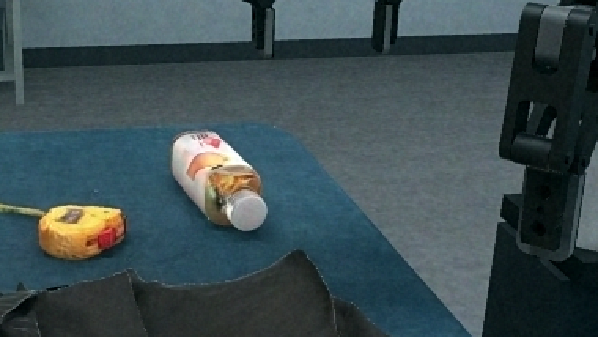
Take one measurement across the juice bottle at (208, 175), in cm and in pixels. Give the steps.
True size: about 6.9 cm
Edges: (189, 195), (234, 150)
Size in pixels = sqrt((234 - 189)^2 + (195 - 150)^2) = 64 px
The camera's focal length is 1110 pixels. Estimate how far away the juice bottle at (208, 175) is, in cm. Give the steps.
Depth = focal length * true size / size in pixels = 1110 * 6.9 / 64 = 119.7 cm
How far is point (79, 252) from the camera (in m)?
1.066
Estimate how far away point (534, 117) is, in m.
0.432
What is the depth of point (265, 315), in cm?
84.8
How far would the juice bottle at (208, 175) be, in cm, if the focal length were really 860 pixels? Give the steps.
Depth = focal length * true size / size in pixels = 860 * 6.9 / 64 = 92.7 cm
